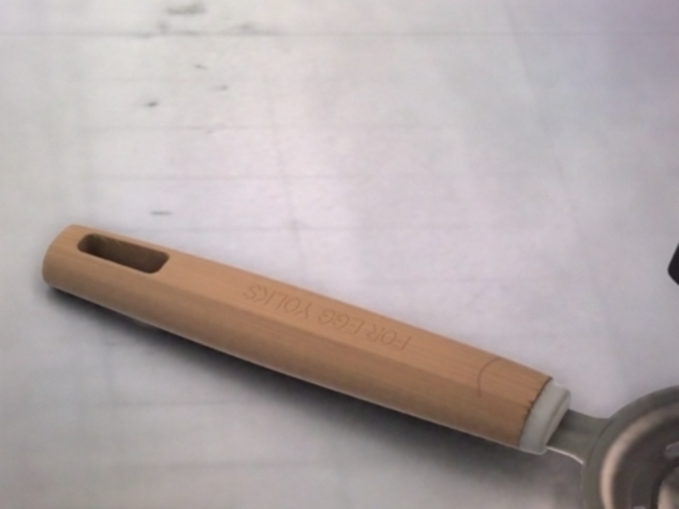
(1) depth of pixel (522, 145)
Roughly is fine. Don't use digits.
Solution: Sixty-six centimetres.
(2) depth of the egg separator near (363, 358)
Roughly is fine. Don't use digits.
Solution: Fifty-six centimetres.
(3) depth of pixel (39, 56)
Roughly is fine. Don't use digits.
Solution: Sixty-six centimetres.
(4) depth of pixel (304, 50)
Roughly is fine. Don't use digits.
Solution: Sixty-eight centimetres.
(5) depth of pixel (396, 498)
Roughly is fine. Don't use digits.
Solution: Fifty-six centimetres.
